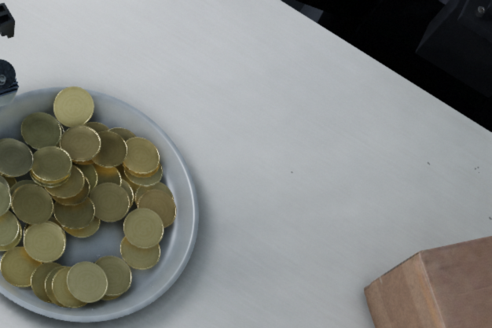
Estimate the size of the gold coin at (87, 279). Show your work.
Actual size ≈ 3.4 cm
Edges: (87, 261), (87, 302)
Size in pixels = 302 − 261 = 41 px
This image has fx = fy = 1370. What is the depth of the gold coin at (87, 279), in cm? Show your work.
Distance = focal length × actual size ÷ size in pixels = 1370 × 3.4 ÷ 41 = 113.6 cm
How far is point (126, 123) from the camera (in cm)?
113.4
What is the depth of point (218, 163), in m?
1.16
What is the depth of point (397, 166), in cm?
120.6
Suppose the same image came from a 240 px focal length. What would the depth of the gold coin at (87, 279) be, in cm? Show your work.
Distance = focal length × actual size ÷ size in pixels = 240 × 3.4 ÷ 41 = 19.9 cm
